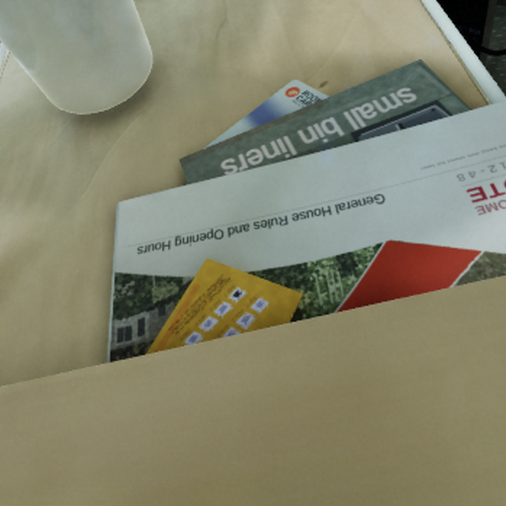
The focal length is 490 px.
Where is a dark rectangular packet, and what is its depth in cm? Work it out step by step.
Pixel: (353, 122)
Endpoints: (179, 160), (446, 84)
Size in pixels = √((446 - 179)² + (160 - 84)²) = 278 px
Physical size ≈ 15.8 cm
Distance = focal length × physical size / size in pixels = 490 × 15.8 / 278 = 27.8 cm
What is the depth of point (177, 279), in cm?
23.9
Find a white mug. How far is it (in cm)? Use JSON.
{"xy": [50, 2], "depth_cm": 26.9}
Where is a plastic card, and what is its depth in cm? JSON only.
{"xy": [273, 110], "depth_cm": 30.2}
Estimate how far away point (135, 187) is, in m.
0.294
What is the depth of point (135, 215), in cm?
26.9
